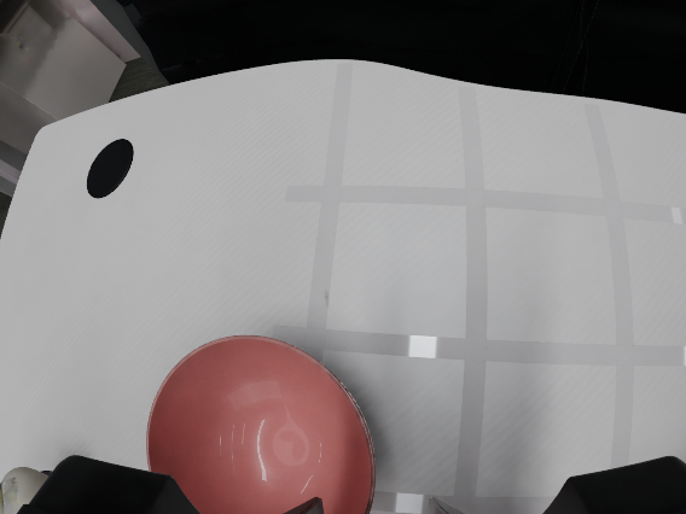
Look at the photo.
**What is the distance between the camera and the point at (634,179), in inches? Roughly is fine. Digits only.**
8

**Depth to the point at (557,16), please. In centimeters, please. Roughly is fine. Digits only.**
46

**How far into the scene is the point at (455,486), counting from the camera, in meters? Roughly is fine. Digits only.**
0.18

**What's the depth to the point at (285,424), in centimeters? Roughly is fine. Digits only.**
21

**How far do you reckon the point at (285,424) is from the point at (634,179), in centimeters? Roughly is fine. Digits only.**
27

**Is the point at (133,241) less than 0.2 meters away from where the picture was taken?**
Nope.

